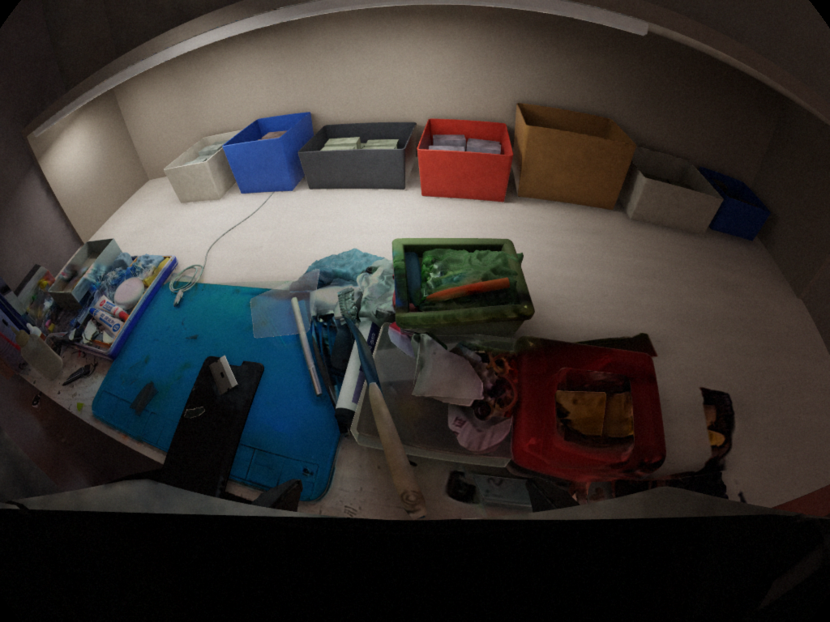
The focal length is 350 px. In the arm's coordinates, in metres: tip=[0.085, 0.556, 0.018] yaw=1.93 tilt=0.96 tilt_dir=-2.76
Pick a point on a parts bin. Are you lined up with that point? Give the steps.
Parts bin: pixel (583, 171)
Going straight down, the gripper lands at: (420, 515)
Gap right in the picture ≈ 0.226 m
Gap up in the picture ≈ 0.381 m
Picture right, in the arm's axes = (cos(yaw), sin(yaw)) = (cos(1.93), sin(1.93)) = (-0.352, 0.936)
Picture up, in the arm's axes = (-sin(yaw), cos(yaw)) = (-0.936, -0.352)
Move = gap right × picture right + gap up × picture up = 0.226 × (-0.352, 0.936) + 0.381 × (-0.936, -0.352) = (-0.436, 0.077) m
New position = tip + move = (0.085, 0.556) + (-0.436, 0.077) = (-0.351, 0.633) m
Distance to move = √((-0.436)² + 0.077²) = 0.443 m
Lined up (within 0.02 m)? 0.443 ≥ 0.02, so no
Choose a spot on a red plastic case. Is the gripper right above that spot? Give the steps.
Red plastic case: pixel (606, 398)
Going straight down, the gripper lands at: (420, 515)
Gap right in the picture ≈ 0.129 m
Gap up in the picture ≈ 0.063 m
Picture right, in the arm's axes = (cos(yaw), sin(yaw)) = (cos(1.93), sin(1.93)) = (-0.352, 0.936)
Picture up, in the arm's axes = (-sin(yaw), cos(yaw)) = (-0.936, -0.352)
Move = gap right × picture right + gap up × picture up = 0.129 × (-0.352, 0.936) + 0.063 × (-0.936, -0.352) = (-0.104, 0.099) m
New position = tip + move = (0.085, 0.556) + (-0.104, 0.099) = (-0.019, 0.655) m
Distance to move = √((-0.104)² + 0.099²) = 0.144 m
Lined up (within 0.02 m)? 0.144 ≥ 0.02, so no
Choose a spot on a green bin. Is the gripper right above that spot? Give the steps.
Green bin: pixel (481, 269)
Going straight down, the gripper lands at: (420, 515)
Gap right in the picture ≈ 0.053 m
Gap up in the picture ≈ 0.178 m
Picture right, in the arm's axes = (cos(yaw), sin(yaw)) = (cos(1.93), sin(1.93)) = (-0.352, 0.936)
Picture up, in the arm's axes = (-sin(yaw), cos(yaw)) = (-0.936, -0.352)
Move = gap right × picture right + gap up × picture up = 0.053 × (-0.352, 0.936) + 0.178 × (-0.936, -0.352) = (-0.185, -0.013) m
New position = tip + move = (0.085, 0.556) + (-0.185, -0.013) = (-0.100, 0.543) m
Distance to move = √((-0.185)² + (-0.013)²) = 0.185 m
Lined up (within 0.02 m)? 0.185 ≥ 0.02, so no
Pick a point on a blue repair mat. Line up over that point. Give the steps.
Blue repair mat: pixel (275, 436)
Going straight down, the gripper lands at: (420, 515)
Gap right in the picture ≈ -0.114 m
Gap up in the picture ≈ 0.060 m
Picture right, in the arm's axes = (cos(yaw), sin(yaw)) = (cos(1.93), sin(1.93)) = (-0.352, 0.936)
Picture up, in the arm's axes = (-sin(yaw), cos(yaw)) = (-0.936, -0.352)
Move = gap right × picture right + gap up × picture up = -0.114 × (-0.352, 0.936) + 0.060 × (-0.936, -0.352) = (-0.016, -0.128) m
New position = tip + move = (0.085, 0.556) + (-0.016, -0.128) = (0.069, 0.428) m
Distance to move = √((-0.016)² + (-0.128)²) = 0.129 m
Lined up before moving (within 0.02 m)? 0.129 ≥ 0.02, so no
